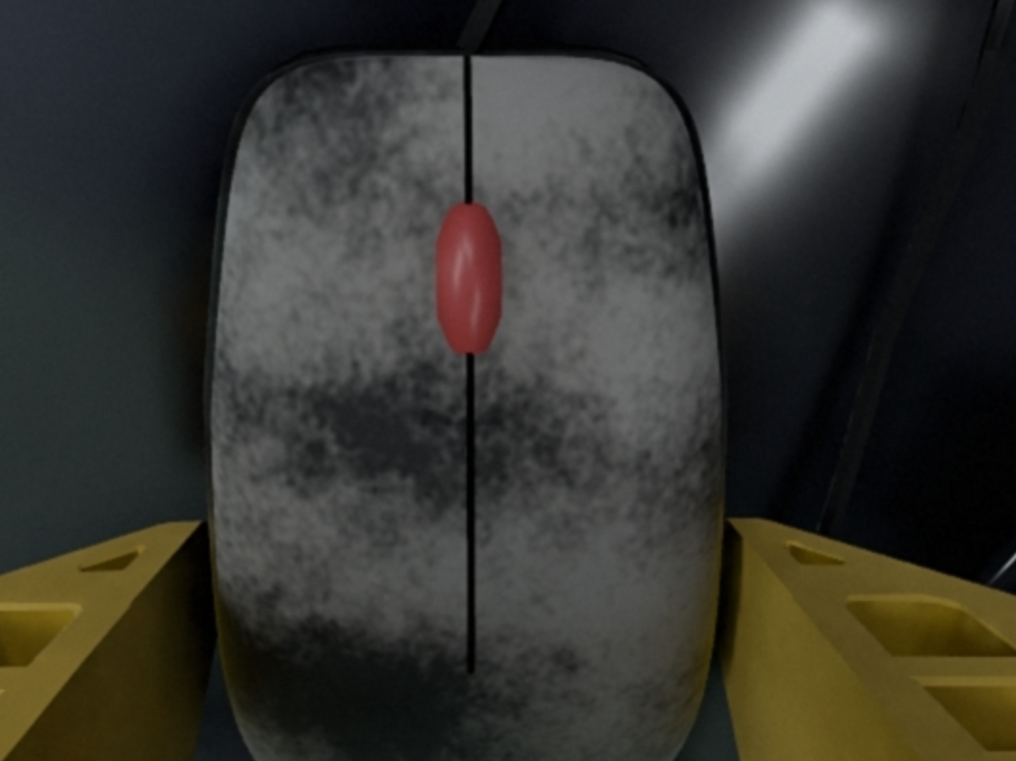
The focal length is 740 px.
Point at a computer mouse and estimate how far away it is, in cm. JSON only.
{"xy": [506, 422], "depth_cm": 6.9}
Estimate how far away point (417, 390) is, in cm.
6.8
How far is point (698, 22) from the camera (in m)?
0.09
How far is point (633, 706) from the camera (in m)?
0.08
